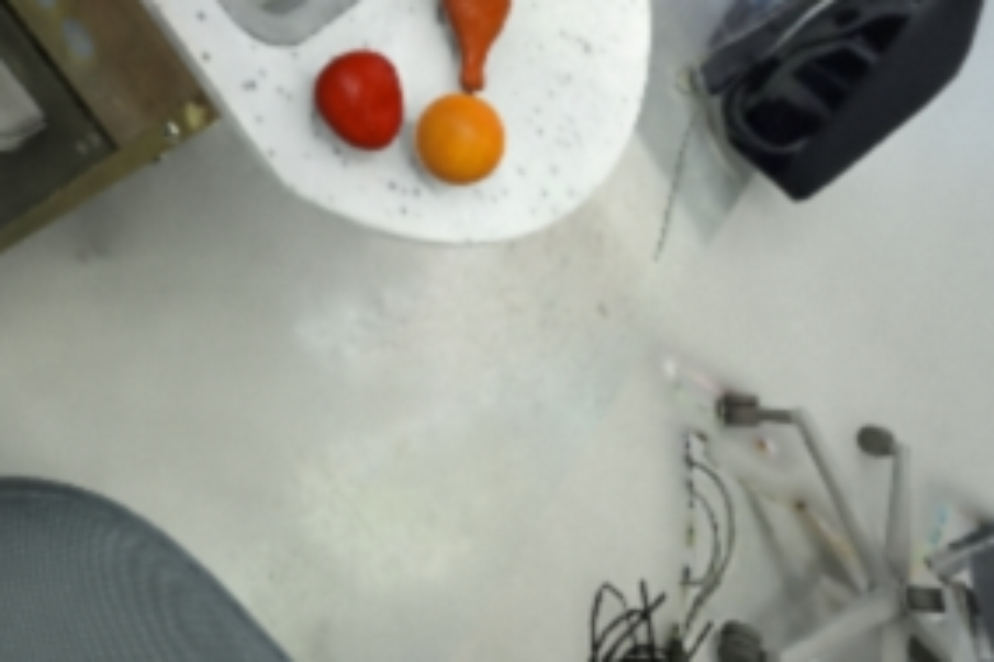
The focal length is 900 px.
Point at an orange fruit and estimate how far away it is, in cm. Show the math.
Position in the image: (467, 124)
Edge pixels: (413, 140), (504, 140)
Apparent size = 504 - 413 = 91 px
Real size ~ 4.0 cm
Depth = focal length * real size / apparent size = 900 * 4.0 / 91 = 39.6 cm
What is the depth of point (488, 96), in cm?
47.1
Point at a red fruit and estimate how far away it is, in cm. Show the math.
Position in the image: (362, 120)
Edge pixels: (357, 49), (357, 146)
Apparent size = 146 - 49 = 97 px
Real size ~ 4.0 cm
Depth = focal length * real size / apparent size = 900 * 4.0 / 97 = 37.1 cm
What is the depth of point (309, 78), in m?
0.393
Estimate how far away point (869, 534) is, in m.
1.570
